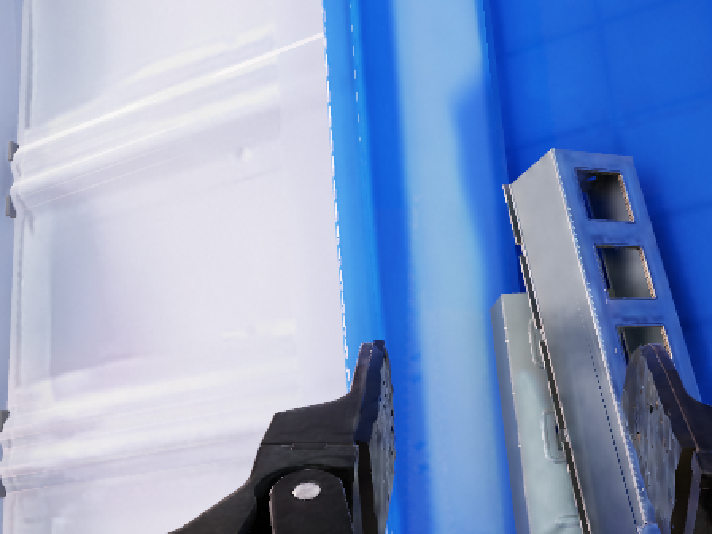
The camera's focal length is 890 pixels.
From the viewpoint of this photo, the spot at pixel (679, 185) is 23.2 centimetres away.
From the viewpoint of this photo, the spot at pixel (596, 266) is 20.4 centimetres away.
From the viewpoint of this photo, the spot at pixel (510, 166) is 26.1 centimetres away.
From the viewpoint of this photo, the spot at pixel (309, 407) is 13.9 centimetres away.
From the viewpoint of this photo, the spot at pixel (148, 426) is 32.2 centimetres away.
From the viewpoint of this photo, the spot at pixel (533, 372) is 21.5 centimetres away.
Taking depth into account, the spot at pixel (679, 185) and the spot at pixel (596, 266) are 4.7 centimetres apart.
